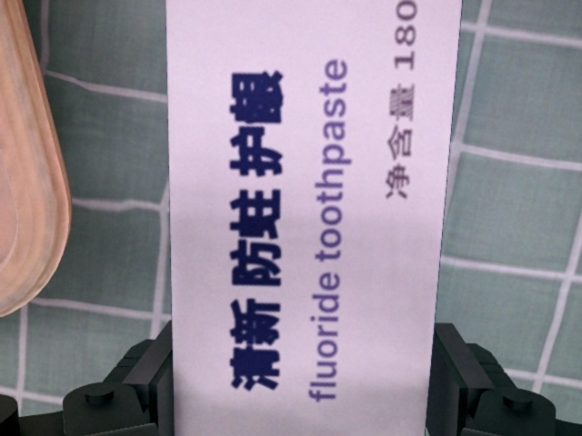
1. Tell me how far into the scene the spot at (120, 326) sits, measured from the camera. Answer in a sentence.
The range from the camera to the spot at (120, 326) is 227 mm.
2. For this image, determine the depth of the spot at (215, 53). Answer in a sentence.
By my estimate, the spot at (215, 53) is 111 mm from the camera.
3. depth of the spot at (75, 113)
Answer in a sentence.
In camera coordinates, the spot at (75, 113) has a depth of 211 mm.
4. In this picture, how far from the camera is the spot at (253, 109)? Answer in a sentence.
Looking through the camera, the spot at (253, 109) is about 113 mm away.
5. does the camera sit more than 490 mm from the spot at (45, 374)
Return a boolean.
False
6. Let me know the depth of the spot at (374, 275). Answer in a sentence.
Looking through the camera, the spot at (374, 275) is about 118 mm away.
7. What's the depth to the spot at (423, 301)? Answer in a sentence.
The camera sees the spot at (423, 301) at a depth of 119 mm.
